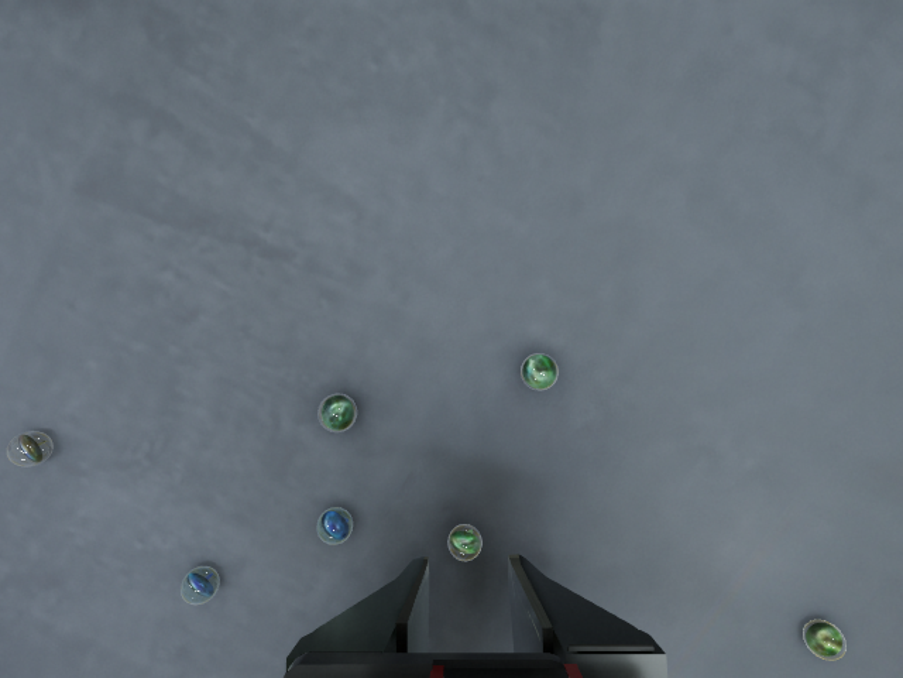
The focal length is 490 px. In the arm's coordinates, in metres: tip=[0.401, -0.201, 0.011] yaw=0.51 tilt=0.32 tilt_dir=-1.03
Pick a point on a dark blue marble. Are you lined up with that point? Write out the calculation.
Dark blue marble: pixel (194, 592)
Spot straight below the gripper: (468, 559)
Error right in the picture: about -0.106 m
Error up in the picture: about -0.004 m
Picture right, in the arm's axes = (cos(yaw), sin(yaw)) = (cos(0.51), sin(0.51)) = (0.873, 0.488)
Picture up, in the arm's axes = (-sin(yaw), cos(yaw)) = (-0.488, 0.873)
Move = error right * picture right + error up * picture up = -0.106 * (0.873, 0.488) + (-0.004) * (-0.488, 0.873) = (-0.091, -0.055) m
Goal = tip + move = (0.401, -0.201) + (-0.091, -0.055) = (0.310, -0.256) m
Length of the move = sqrt((-0.091)^2 + (-0.055)^2) = 0.106 m
Lined up (within 0.02 m)? 0.106 >= 0.02, so no
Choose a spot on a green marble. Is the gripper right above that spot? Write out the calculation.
Green marble: pixel (835, 646)
Spot straight below the gripper: (468, 559)
Error right in the picture: about 0.147 m
Error up in the picture: about -0.031 m
Picture right, in the arm's axes = (cos(yaw), sin(yaw)) = (cos(0.51), sin(0.51)) = (0.873, 0.488)
Picture up, in the arm's axes = (-sin(yaw), cos(yaw)) = (-0.488, 0.873)
Move = error right * picture right + error up * picture up = 0.147 * (0.873, 0.488) + (-0.031) * (-0.488, 0.873) = (0.143, 0.045) m
Goal = tip + move = (0.401, -0.201) + (0.143, 0.045) = (0.544, -0.156) m
Length of the move = sqrt(0.143^2 + 0.045^2) = 0.150 m
Lined up (within 0.02 m)? 0.150 >= 0.02, so no
